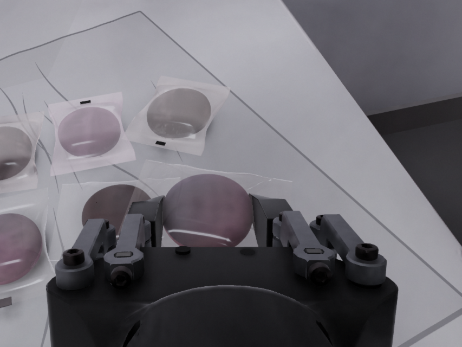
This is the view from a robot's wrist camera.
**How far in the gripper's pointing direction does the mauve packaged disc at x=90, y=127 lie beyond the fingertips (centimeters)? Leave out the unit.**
9.9

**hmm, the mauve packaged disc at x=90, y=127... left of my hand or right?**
left

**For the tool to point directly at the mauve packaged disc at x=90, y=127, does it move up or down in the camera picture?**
up

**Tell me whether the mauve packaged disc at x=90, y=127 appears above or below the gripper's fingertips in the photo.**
above

